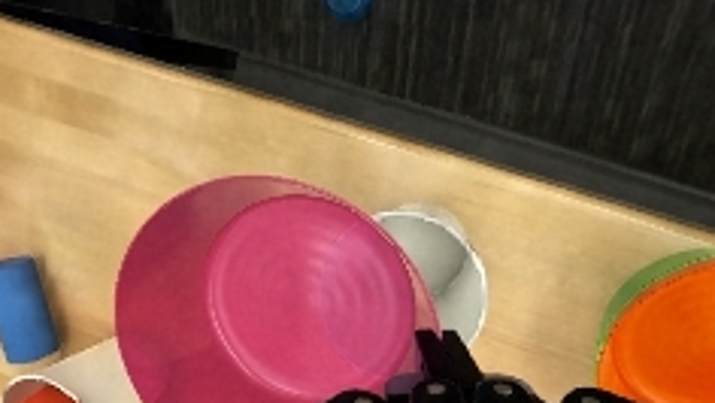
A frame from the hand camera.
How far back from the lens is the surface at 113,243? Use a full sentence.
In this image, the depth of the surface at 113,243 is roughly 35.5 cm.

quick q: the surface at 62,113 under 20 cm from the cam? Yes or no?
No

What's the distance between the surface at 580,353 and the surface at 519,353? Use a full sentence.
From the surface at 580,353 to the surface at 519,353 it is 3.4 cm.

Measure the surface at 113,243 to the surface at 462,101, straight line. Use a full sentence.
Going straight from the surface at 113,243 to the surface at 462,101 covers 103.7 cm.

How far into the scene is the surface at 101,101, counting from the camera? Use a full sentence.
From where the picture was taken, the surface at 101,101 is about 33.7 cm away.

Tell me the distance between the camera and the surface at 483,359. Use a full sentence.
Relative to the camera, the surface at 483,359 sits at a depth of 30.8 cm.

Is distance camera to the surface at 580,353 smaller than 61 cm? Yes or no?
Yes

